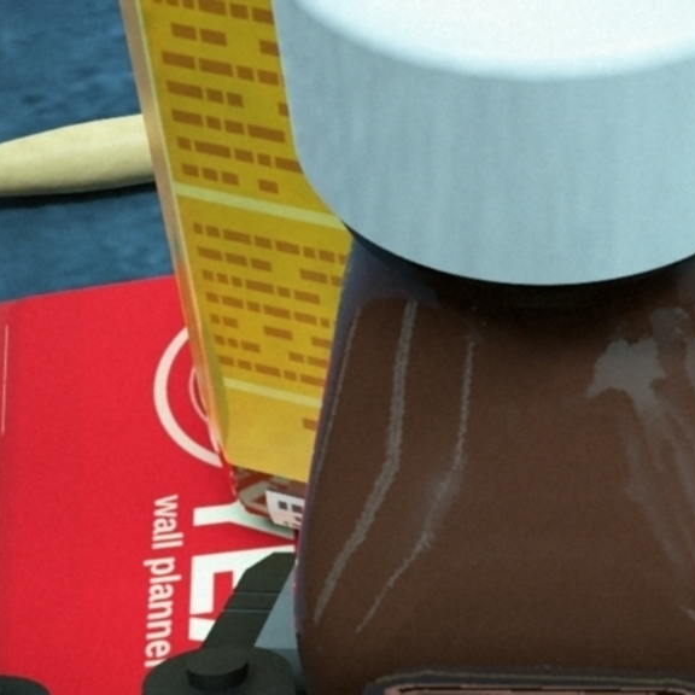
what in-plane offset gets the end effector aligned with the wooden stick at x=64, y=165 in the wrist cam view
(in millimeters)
left by 115 mm, up by 27 mm
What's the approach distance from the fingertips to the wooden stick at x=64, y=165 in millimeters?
roughly 181 mm
